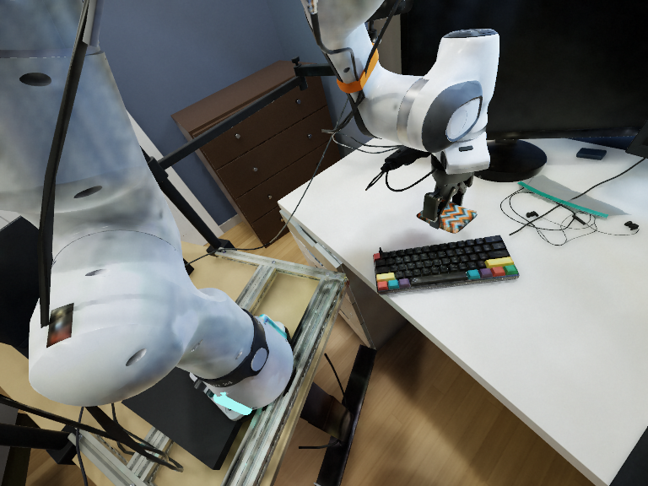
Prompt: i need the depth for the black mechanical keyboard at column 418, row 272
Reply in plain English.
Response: Estimated at 58.8 cm.

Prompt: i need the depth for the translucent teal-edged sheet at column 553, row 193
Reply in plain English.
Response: 65.9 cm from the camera.

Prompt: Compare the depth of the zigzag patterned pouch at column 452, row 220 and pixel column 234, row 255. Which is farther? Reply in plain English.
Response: I'd go with pixel column 234, row 255.

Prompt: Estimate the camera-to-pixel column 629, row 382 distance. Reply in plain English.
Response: About 40.3 cm from the camera.

